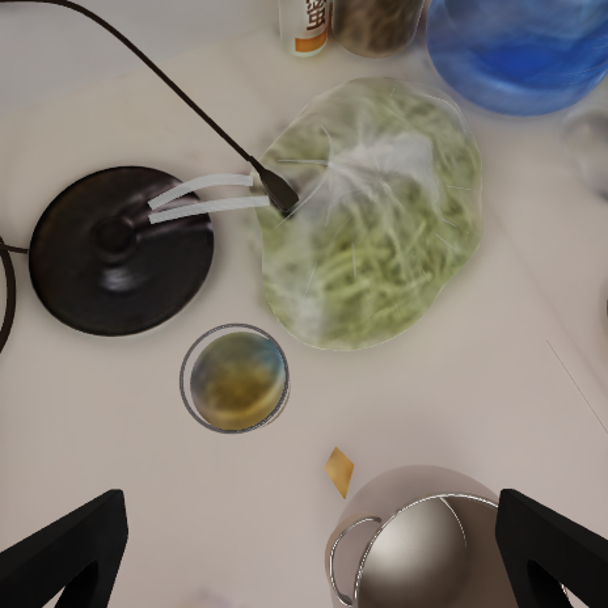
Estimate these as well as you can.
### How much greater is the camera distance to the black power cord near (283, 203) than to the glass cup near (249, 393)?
approximately 1.8 inches

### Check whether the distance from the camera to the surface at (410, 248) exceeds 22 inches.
no

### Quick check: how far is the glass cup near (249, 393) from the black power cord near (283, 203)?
approximately 5.8 inches

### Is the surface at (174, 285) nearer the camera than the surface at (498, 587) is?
no

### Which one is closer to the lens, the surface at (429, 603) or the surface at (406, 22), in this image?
the surface at (429, 603)

